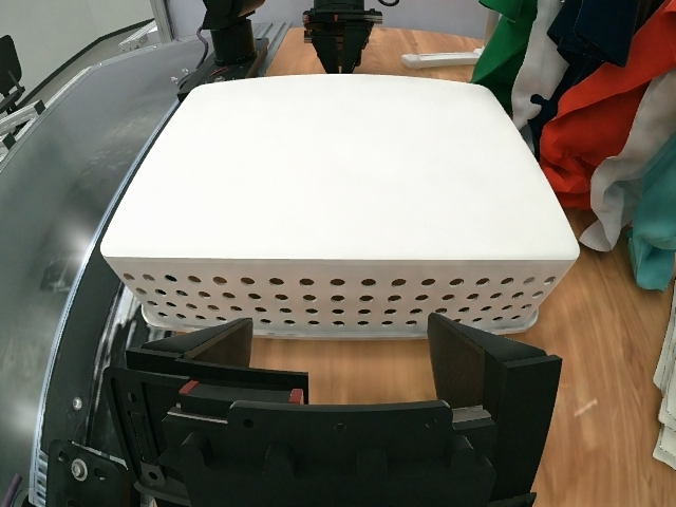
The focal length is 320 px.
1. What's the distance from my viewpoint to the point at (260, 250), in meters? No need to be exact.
0.14 m
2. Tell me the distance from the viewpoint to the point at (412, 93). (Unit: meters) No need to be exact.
0.22 m
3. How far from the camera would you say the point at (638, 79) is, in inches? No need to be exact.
5 in
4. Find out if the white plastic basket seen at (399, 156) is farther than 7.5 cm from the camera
Yes
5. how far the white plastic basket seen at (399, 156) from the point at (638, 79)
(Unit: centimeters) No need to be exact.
18 cm
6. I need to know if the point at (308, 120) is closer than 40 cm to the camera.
Yes
